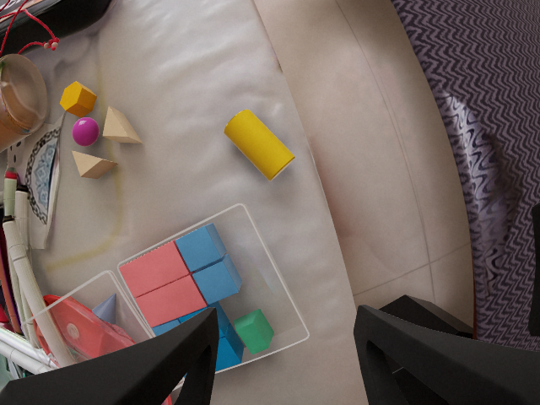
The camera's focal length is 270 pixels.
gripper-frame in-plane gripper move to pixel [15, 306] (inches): 9.1 left, then 2.3 down
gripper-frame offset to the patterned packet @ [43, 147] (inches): 7.3 left, then 2.8 up, then 3.1 forward
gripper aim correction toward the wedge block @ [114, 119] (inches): 3.9 left, then 3.2 up
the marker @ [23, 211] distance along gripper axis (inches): 2.4
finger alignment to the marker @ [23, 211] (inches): 7.9 left, then 0.9 up
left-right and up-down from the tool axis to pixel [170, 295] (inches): 2.4 left, then 0.6 down
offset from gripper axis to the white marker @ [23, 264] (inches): 7.4 left, then 0.4 down
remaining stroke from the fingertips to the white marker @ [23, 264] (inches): 1.6
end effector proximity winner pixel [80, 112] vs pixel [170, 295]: pixel [170, 295]
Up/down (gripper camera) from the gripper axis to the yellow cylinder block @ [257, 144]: up
